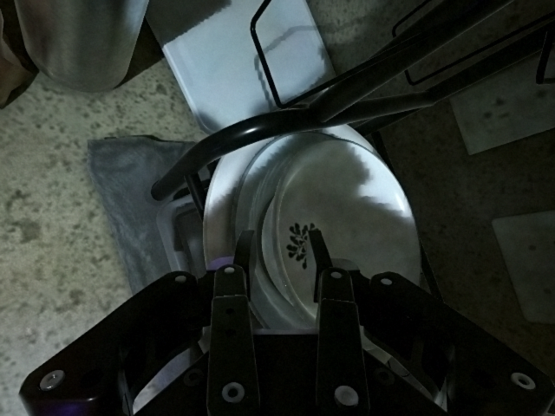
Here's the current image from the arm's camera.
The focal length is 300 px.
I need to know which of the black dish rack located at column 424, row 31 and the point at column 281, row 408 is farther from the camera. Return JSON.
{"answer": "black dish rack located at column 424, row 31"}
What depth would a depth sensor at the camera report for the point at column 12, row 264? In cm, please. Return JSON.
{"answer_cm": 20.6}
Let me know the depth of the point at column 221, row 178. In cm, please. Return JSON.
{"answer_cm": 19.6}
How much is the distance from the point at column 246, row 228 to the point at column 281, row 408? In cm, please. Return JSON.
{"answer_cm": 13.4}
